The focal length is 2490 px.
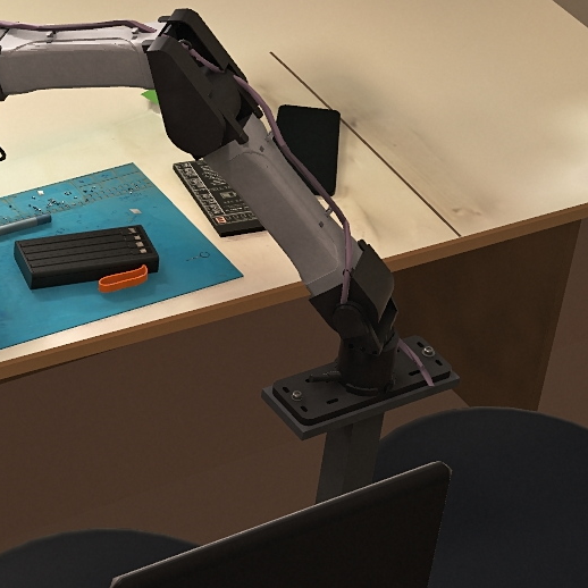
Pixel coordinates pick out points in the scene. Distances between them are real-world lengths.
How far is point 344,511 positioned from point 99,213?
701mm

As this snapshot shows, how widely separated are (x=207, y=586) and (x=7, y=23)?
0.680m

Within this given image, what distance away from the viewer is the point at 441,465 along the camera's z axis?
2.388 meters

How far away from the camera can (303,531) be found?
7.563ft

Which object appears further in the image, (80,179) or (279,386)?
(80,179)

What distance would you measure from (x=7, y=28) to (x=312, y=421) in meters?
0.523

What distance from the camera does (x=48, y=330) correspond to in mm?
2718

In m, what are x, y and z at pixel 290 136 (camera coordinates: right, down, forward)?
(-0.005, -0.193, 3.057)

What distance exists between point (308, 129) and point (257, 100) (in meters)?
0.507

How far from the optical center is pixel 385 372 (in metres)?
2.674

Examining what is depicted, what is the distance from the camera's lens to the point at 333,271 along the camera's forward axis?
259.9 centimetres

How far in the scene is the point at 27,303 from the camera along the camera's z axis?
9.030ft

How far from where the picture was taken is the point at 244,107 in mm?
2577

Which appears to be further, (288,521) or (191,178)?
(191,178)

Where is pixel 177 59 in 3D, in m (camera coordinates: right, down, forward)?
(-0.117, -0.235, 2.498)

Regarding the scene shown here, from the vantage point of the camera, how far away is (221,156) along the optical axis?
2.555 meters

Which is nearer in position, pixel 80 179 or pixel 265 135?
pixel 265 135

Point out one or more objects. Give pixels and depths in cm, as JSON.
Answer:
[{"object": "black power bank", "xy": [114, 273], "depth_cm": 279.8}]
